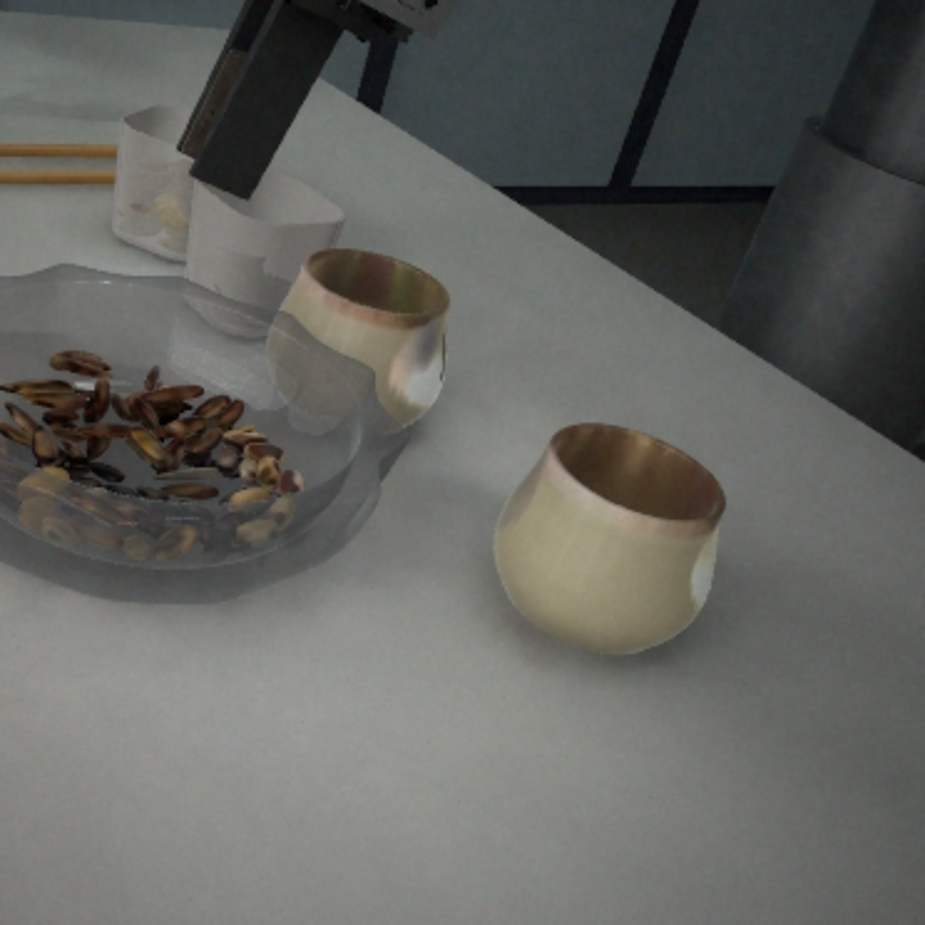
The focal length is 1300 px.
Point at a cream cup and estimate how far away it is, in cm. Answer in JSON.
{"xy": [650, 553], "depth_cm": 44.2}
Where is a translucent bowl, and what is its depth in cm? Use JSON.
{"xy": [195, 322], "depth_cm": 52.5}
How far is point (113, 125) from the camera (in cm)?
84.2
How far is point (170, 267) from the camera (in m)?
0.673
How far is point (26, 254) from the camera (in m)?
0.644
